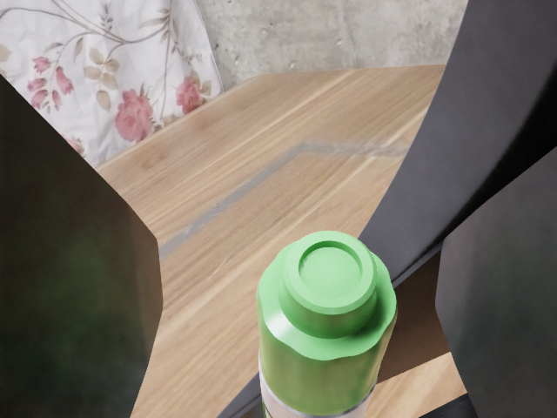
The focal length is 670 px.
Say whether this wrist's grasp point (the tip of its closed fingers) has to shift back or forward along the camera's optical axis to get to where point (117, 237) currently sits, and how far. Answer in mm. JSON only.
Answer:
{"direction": "back", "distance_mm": 25}

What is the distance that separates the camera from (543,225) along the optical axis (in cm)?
6.0

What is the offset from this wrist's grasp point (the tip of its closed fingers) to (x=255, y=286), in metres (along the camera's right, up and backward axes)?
(-0.018, -0.043, -0.351)

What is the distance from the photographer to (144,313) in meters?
0.084

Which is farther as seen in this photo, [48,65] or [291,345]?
[48,65]

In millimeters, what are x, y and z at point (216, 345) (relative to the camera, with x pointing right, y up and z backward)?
(-37, -82, -399)

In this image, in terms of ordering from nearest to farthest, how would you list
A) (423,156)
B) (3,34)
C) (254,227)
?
(423,156) < (254,227) < (3,34)

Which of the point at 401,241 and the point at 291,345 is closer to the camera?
the point at 291,345

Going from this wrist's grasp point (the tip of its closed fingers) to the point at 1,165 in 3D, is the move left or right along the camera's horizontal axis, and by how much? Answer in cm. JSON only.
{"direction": "left", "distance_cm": 2.2}

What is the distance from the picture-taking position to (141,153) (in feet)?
2.524

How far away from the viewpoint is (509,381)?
0.227ft

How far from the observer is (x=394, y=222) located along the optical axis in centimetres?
11.1

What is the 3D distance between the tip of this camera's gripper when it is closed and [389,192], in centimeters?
2.6

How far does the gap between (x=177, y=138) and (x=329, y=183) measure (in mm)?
281

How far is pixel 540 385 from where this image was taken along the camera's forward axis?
0.062 meters

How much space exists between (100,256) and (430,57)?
76.4 centimetres

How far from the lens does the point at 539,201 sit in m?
0.061

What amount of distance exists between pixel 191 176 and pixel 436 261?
565 millimetres

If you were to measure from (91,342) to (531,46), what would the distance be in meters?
0.060

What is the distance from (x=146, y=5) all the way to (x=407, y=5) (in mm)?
312

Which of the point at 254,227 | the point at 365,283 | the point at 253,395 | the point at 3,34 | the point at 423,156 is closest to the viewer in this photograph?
the point at 365,283

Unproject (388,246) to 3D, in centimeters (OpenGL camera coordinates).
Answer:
(1.9, -0.6, -11.2)

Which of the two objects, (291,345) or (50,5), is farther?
(50,5)

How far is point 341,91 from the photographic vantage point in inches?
30.60

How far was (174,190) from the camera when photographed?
64.0 centimetres

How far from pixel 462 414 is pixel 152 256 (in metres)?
0.050

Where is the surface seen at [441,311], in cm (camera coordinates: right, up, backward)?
(2.3, -1.4, -9.4)
